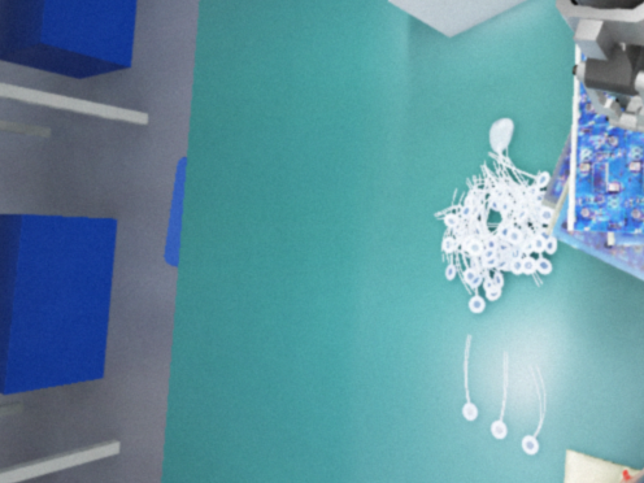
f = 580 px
### distance camera the point at (470,274)
~0.63 meters

### Is the separation between the point at (417,481) and the camera under 0.4 meters?
No

### For this image, determine the depth of the point at (433,416).
~0.67 meters

### I need to know: is the point at (361,196) nearer the camera than the point at (549,348) is?
No

